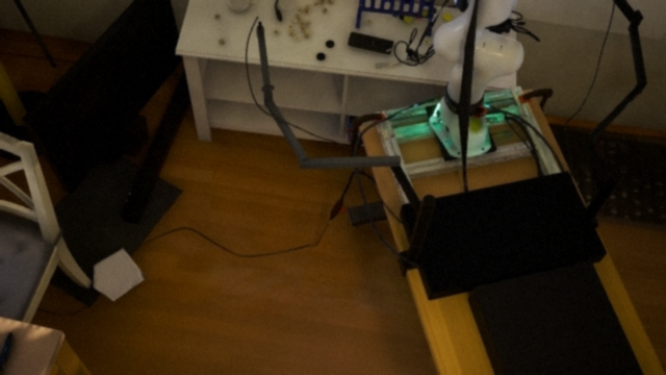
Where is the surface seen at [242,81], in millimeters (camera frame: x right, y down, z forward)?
(-358, -420, 3130)

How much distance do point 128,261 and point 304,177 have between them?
785 mm

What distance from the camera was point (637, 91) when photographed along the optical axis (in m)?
2.387

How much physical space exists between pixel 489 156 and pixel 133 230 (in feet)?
4.785

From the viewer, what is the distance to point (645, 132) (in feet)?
11.356

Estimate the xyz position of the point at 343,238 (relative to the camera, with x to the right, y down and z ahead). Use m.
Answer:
(0.044, 0.202, 3.150)

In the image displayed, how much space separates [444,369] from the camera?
7.036ft

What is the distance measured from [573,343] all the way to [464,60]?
81.2 centimetres

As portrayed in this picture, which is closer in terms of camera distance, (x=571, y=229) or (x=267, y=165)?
(x=571, y=229)

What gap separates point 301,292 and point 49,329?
1097 millimetres

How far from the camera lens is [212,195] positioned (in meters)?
3.217

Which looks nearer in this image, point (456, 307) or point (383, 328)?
point (456, 307)

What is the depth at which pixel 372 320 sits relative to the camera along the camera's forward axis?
2982 mm

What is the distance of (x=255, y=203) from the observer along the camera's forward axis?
3207mm

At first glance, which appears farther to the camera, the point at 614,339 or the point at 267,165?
the point at 267,165

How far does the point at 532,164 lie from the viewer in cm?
249.8

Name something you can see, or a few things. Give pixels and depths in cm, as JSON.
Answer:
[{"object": "black remote control", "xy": [370, 43], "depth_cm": 282.2}]

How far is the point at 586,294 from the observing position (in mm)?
2181
